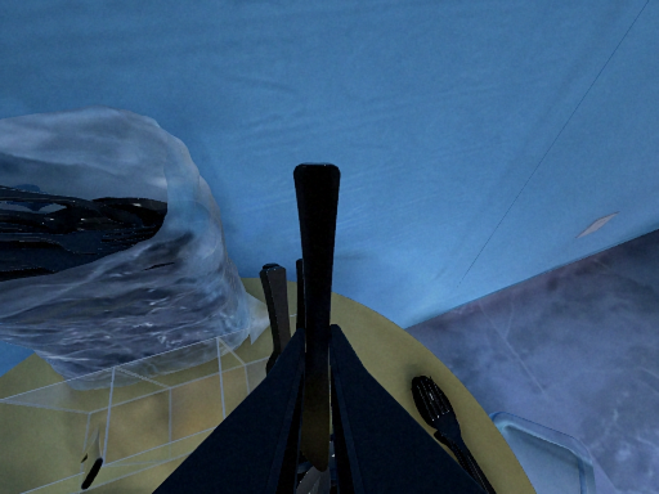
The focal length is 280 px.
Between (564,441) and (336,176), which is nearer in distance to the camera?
(336,176)

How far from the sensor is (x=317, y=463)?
0.151 metres

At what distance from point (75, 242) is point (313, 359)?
0.162 meters

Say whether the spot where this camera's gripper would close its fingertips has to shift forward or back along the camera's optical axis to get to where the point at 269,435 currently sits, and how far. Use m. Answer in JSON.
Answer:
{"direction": "back", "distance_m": 0.057}

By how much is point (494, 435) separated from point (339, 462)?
0.901 ft

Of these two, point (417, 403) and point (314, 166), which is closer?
point (314, 166)

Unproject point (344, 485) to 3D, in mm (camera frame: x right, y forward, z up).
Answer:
(4, 79, -66)

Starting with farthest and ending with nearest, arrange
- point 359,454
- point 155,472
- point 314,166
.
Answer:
point 155,472
point 314,166
point 359,454

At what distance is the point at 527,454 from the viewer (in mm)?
656

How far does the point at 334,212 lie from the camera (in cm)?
8.7

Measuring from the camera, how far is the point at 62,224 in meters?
0.182

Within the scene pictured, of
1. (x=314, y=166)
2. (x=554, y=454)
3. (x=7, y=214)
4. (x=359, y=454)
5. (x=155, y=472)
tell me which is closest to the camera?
(x=359, y=454)

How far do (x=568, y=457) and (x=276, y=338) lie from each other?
833 millimetres

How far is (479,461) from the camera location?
26.3 centimetres

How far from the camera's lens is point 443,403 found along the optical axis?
0.276m

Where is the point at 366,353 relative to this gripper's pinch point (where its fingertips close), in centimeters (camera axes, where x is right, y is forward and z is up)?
(4.6, 20.4, -8.2)

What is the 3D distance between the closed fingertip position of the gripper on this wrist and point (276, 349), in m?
0.143

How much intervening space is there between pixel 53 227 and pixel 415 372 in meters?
0.329

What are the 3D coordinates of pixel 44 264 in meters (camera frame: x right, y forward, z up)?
(-0.163, 0.163, -0.010)

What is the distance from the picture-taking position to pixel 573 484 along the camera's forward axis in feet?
2.058

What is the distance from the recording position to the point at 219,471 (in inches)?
1.87

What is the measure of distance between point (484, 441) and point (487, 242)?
47.0 cm

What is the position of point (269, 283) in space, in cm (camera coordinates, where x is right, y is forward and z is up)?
(-4.4, 21.0, -2.7)

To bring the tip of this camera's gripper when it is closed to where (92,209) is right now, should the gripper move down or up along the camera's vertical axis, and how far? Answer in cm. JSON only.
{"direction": "up", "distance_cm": 6.1}

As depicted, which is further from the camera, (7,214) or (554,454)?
(554,454)

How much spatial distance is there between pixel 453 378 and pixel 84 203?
35.6cm

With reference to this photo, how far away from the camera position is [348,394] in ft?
0.212
